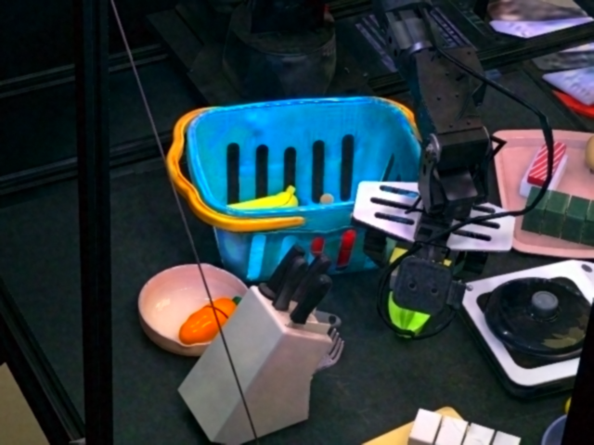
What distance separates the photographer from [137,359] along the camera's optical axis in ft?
5.493

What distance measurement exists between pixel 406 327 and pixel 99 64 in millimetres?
581

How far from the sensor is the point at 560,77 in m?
2.489

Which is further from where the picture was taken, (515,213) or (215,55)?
(215,55)

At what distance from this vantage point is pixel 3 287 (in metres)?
1.713

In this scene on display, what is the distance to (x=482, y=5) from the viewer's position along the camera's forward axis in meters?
2.348

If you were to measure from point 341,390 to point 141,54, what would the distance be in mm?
583

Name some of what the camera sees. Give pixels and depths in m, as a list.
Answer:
- dark pot lid (560, 319): 1.688 m
- toy kitchen knife (291, 283): 1.538 m
- fork (321, 366): 1.580 m

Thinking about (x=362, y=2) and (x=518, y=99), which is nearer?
(x=518, y=99)

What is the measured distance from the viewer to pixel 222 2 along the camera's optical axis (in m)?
2.024

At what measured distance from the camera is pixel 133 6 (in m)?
2.095

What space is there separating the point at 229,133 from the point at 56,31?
35.2cm

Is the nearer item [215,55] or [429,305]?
[429,305]

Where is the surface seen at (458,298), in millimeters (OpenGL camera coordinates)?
(145, -68, -1488)

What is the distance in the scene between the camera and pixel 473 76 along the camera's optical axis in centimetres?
145.5

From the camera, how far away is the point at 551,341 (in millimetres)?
1665

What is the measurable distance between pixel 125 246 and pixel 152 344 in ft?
0.500

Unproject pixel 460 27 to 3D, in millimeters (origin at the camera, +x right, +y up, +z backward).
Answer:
(213, 254, -2165)
